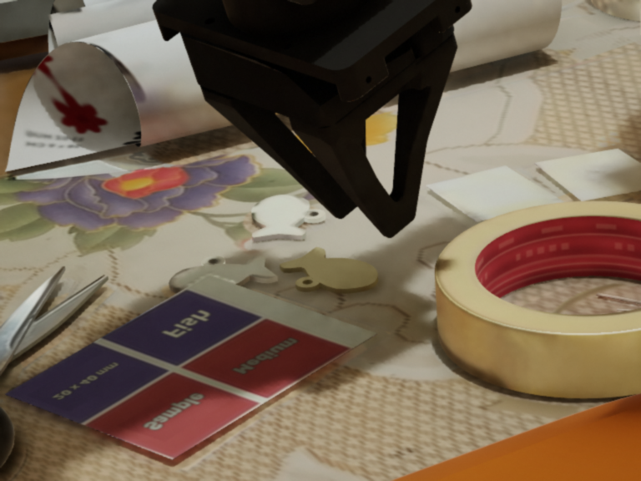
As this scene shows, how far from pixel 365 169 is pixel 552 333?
93 mm

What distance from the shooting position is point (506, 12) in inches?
43.58

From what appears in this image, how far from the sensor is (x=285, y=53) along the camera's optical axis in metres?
0.838

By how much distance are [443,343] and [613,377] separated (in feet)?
0.229

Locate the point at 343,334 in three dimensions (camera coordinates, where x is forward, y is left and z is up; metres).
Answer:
(0.901, -0.008, -0.034)

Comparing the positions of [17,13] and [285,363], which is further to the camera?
[17,13]

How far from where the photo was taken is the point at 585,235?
3.036 ft

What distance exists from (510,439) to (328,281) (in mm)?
222

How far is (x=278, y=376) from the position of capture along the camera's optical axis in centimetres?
87.5

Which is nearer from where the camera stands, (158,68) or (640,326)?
(640,326)

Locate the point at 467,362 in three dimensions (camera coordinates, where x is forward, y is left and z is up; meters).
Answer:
(0.869, -0.052, -0.043)

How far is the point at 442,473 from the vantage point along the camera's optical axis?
2.329 feet

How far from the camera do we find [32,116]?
3.553ft

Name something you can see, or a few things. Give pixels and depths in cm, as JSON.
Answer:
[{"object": "white fish tag", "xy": [210, 263], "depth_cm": 96.1}, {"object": "small white square", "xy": [612, 177], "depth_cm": 100.9}, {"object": "pale yellow fish-shaped tag", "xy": [355, 276], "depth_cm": 94.1}, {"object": "masking tape roll", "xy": [543, 349], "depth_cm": 84.4}, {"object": "scissors", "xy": [16, 333], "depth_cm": 90.9}]

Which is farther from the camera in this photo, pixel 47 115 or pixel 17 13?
pixel 17 13

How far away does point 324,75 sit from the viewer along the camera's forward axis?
0.828 meters

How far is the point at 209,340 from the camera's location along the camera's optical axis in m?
0.903
